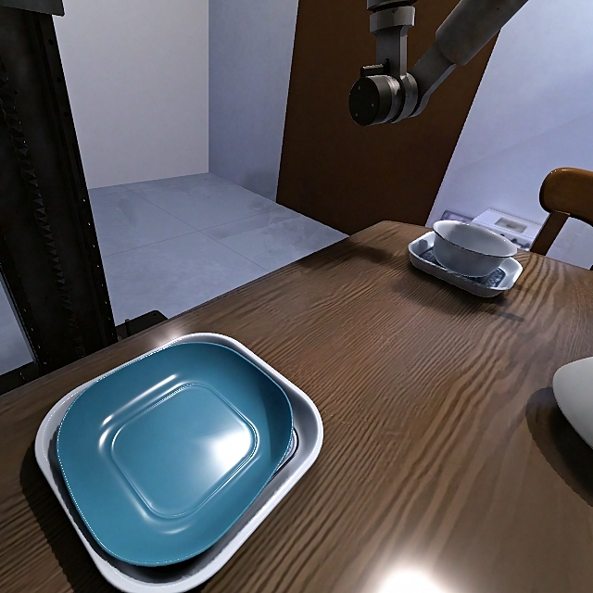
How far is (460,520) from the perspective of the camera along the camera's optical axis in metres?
0.222

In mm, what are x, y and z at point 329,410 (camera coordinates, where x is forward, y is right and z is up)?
(277, 27, -93)

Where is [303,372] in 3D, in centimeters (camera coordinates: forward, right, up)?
(30.7, 0.6, -6.9)

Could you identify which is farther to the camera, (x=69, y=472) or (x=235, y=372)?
(x=235, y=372)

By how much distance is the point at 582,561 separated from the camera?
21.3 cm

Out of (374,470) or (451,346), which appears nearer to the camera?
(374,470)

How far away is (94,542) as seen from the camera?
0.164 meters

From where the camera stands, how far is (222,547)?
0.568ft

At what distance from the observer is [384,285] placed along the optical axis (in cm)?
45.6

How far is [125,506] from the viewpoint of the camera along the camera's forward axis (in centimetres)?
19.1

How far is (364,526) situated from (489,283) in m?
0.406

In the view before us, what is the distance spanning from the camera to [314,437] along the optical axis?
231 mm

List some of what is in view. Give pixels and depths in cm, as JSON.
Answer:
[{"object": "teal plate", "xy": [183, 410], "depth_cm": 24.7}, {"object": "medium white bowl", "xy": [480, 258], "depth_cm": 45.9}]

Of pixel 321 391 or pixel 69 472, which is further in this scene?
pixel 321 391

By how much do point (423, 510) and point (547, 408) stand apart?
0.587ft

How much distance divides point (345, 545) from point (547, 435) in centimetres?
20.6

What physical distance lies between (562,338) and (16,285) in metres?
0.760

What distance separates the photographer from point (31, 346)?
0.586m
